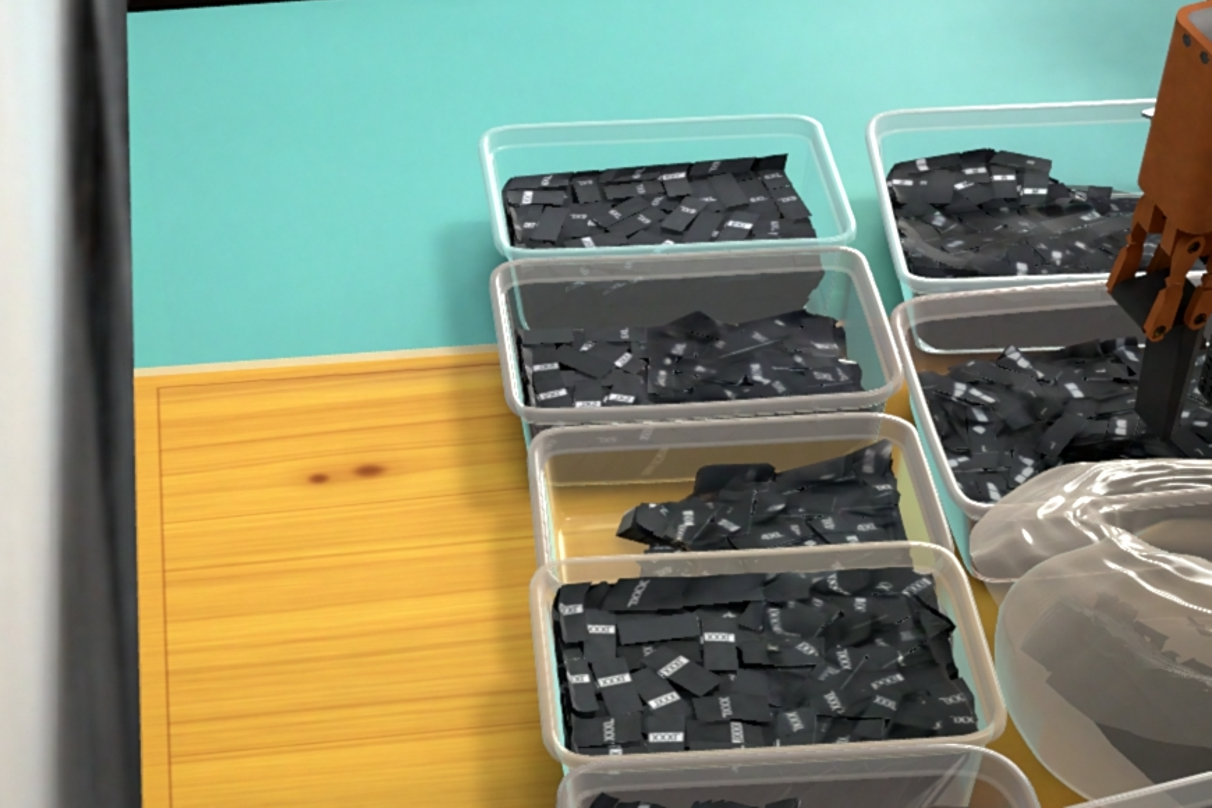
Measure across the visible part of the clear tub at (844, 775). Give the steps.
Real size ≈ 15.9 cm
Edge pixels: (565, 775), (1024, 775)
Size in the image = 1024 - 565 = 459 px
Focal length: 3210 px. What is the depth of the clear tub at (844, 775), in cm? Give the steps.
Depth = focal length × real size / size in the image = 3210 × 15.9 / 459 = 111.2 cm
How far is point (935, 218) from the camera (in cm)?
148.7
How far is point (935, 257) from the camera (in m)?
1.45
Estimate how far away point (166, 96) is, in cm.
165.4
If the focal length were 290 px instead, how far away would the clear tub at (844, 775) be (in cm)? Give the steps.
Depth = focal length × real size / size in the image = 290 × 15.9 / 459 = 10.0 cm
